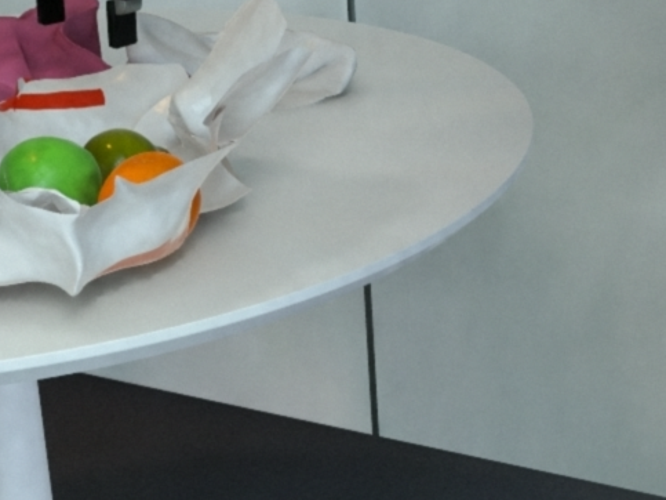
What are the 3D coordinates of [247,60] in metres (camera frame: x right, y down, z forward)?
(-0.063, -0.140, 1.174)

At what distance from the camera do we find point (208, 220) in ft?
3.916

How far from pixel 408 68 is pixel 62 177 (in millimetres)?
549

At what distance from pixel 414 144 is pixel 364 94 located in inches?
6.51

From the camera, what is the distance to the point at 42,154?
111.1 cm

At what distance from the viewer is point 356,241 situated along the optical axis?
1.137 meters

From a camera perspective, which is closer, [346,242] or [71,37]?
[346,242]

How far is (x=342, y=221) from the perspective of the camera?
117.6 centimetres

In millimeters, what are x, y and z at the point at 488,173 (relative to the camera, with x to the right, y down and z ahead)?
(123, -61, 1261)

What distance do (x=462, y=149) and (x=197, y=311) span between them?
0.368 meters

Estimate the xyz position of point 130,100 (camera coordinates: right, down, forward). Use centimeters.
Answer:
(-16.6, -12.2, 129.5)

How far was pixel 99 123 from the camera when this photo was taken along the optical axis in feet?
4.210

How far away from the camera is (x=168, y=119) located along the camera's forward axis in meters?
1.218

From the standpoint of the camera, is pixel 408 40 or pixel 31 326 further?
pixel 408 40

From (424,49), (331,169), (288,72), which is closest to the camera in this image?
(288,72)

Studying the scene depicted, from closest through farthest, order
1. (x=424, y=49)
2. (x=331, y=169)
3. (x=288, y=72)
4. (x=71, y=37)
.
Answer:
1. (x=288, y=72)
2. (x=331, y=169)
3. (x=71, y=37)
4. (x=424, y=49)

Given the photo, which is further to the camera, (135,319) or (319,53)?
(319,53)

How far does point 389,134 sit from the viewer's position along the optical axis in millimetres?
1370

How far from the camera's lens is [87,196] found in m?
1.120

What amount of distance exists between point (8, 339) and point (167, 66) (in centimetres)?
36.1

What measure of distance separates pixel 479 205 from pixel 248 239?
178mm

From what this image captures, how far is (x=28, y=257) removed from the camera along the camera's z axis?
3.364 ft

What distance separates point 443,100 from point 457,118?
0.195 feet
